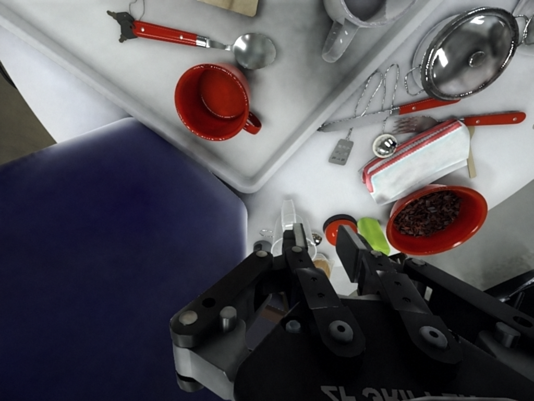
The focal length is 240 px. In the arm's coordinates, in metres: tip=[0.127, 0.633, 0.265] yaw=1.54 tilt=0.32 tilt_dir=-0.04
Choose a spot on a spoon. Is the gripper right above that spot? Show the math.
Spoon: at (256, 46)
Spot straight below the gripper: (297, 122)
Gap right in the picture: about -0.064 m
Gap up in the picture: about 0.101 m
Picture right, in the arm's axes = (cos(yaw), sin(yaw)) = (cos(1.54), sin(1.54)) = (0.031, 1.000)
Picture up, in the arm's axes = (-sin(yaw), cos(yaw)) = (-1.000, 0.031)
Move = gap right * picture right + gap up * picture up = -0.064 * (0.031, 1.000) + 0.101 * (-1.000, 0.031) = (-0.103, -0.061) m
Goal = tip + move = (0.127, 0.633) + (-0.103, -0.061) = (0.024, 0.572) m
Distance to move = sqrt((-0.103)^2 + (-0.061)^2) = 0.120 m
Lined up (within 0.02 m)? 0.120 >= 0.02, so no
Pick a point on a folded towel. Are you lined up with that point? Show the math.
Folded towel: at (386, 186)
Spot straight below the gripper: (297, 122)
Gap right in the picture: about 0.159 m
Gap up in the picture: about -0.096 m
Picture right, in the arm's axes = (cos(yaw), sin(yaw)) = (cos(1.54), sin(1.54)) = (0.031, 1.000)
Picture up, in the arm's axes = (-sin(yaw), cos(yaw)) = (-1.000, 0.031)
Move = gap right * picture right + gap up * picture up = 0.159 * (0.031, 1.000) + (-0.096) * (-1.000, 0.031) = (0.101, 0.156) m
Goal = tip + move = (0.127, 0.633) + (0.101, 0.156) = (0.228, 0.789) m
Distance to move = sqrt(0.101^2 + 0.156^2) = 0.186 m
Lined up (within 0.02 m)? 0.186 >= 0.02, so no
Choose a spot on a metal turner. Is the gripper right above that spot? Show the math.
Metal turner: at (340, 141)
Spot straight below the gripper: (297, 122)
Gap right in the picture: about 0.075 m
Gap up in the picture: about -0.031 m
Picture right, in the arm's axes = (cos(yaw), sin(yaw)) = (cos(1.54), sin(1.54)) = (0.031, 1.000)
Picture up, in the arm's axes = (-sin(yaw), cos(yaw)) = (-1.000, 0.031)
Move = gap right * picture right + gap up * picture up = 0.075 * (0.031, 1.000) + (-0.031) * (-1.000, 0.031) = (0.033, 0.074) m
Goal = tip + move = (0.127, 0.633) + (0.033, 0.074) = (0.160, 0.707) m
Distance to move = sqrt(0.033^2 + 0.074^2) = 0.081 m
Lined up (within 0.02 m)? 0.081 >= 0.02, so no
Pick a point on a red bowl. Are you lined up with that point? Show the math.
Red bowl: at (450, 216)
Spot straight below the gripper: (297, 122)
Gap right in the picture: about 0.294 m
Gap up in the picture: about -0.155 m
Picture right, in the arm's axes = (cos(yaw), sin(yaw)) = (cos(1.54), sin(1.54)) = (0.031, 1.000)
Picture up, in the arm's axes = (-sin(yaw), cos(yaw)) = (-1.000, 0.031)
Move = gap right * picture right + gap up * picture up = 0.294 * (0.031, 1.000) + (-0.155) * (-1.000, 0.031) = (0.164, 0.289) m
Goal = tip + move = (0.127, 0.633) + (0.164, 0.289) = (0.291, 0.922) m
Distance to move = sqrt(0.164^2 + 0.289^2) = 0.332 m
Lined up (within 0.02 m)? 0.332 >= 0.02, so no
